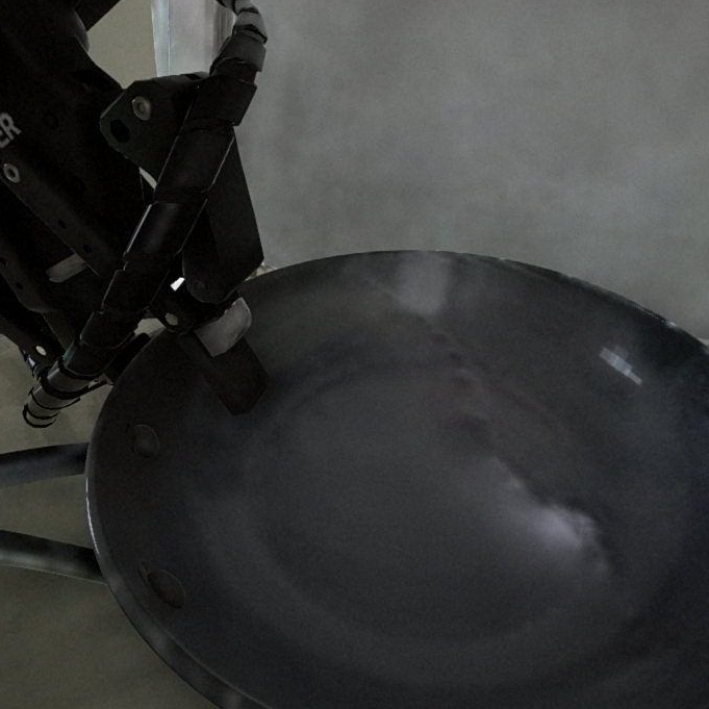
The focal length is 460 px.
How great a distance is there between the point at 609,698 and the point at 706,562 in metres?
0.05

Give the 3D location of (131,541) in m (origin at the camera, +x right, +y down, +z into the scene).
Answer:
(-0.056, 0.047, 0.118)

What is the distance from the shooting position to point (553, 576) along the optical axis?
139mm

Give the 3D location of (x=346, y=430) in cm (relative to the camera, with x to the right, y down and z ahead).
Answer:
(-0.3, 3.1, 19.1)

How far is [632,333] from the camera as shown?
0.612 ft

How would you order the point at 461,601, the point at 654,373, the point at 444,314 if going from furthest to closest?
the point at 444,314
the point at 654,373
the point at 461,601

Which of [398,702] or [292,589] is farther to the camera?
[292,589]

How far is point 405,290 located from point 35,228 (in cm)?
16.0

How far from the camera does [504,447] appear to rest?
181 mm

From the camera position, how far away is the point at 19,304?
18.0 cm

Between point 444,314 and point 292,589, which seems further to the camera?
point 444,314

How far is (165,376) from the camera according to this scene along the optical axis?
0.17m

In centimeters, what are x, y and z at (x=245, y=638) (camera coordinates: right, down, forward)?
(-2.7, 7.1, 11.7)

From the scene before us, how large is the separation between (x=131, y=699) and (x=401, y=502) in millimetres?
91

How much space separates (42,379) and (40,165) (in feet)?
0.20

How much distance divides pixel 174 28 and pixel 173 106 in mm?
491

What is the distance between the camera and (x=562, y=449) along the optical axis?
17.9 cm

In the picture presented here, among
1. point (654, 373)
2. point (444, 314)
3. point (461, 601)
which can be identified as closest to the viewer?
point (461, 601)

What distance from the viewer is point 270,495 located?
166 mm

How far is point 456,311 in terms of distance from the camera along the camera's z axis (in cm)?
23.8

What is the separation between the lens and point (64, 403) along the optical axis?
14.1 centimetres

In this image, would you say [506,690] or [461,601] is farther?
[461,601]

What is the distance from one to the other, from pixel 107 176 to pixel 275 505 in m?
0.12
